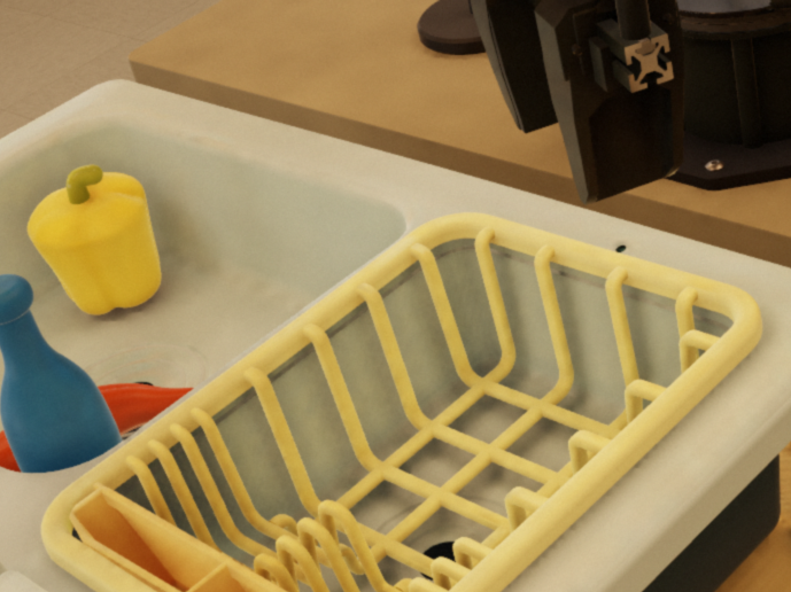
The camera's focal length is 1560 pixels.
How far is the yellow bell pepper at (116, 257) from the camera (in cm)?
63.1
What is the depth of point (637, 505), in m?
0.395
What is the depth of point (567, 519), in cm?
39.1
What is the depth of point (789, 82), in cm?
70.0
